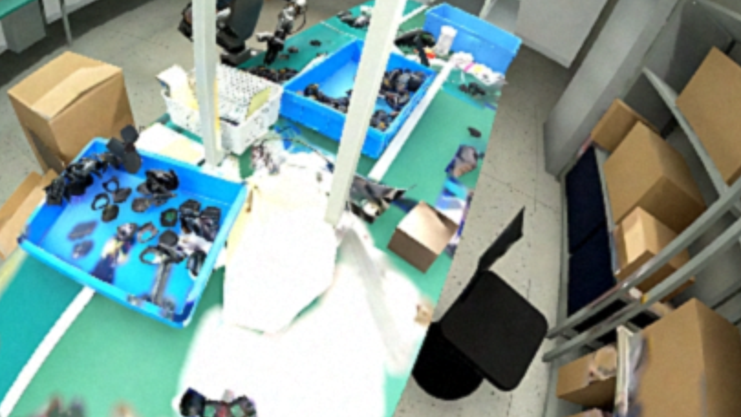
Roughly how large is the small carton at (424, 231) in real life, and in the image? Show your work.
Real size ≈ 15.8 cm
Edge pixels: (404, 260), (439, 211)
Apparent size = √((439 - 404)² + (260 - 211)²) = 60 px
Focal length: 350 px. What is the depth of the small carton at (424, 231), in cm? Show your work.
Depth = focal length × real size / apparent size = 350 × 15.8 / 60 = 92.2 cm
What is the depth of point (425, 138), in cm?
128.4
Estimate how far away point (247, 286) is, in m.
0.76
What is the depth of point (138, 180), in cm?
86.4
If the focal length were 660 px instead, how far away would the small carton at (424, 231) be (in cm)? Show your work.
Depth = focal length × real size / apparent size = 660 × 15.8 / 60 = 173.8 cm
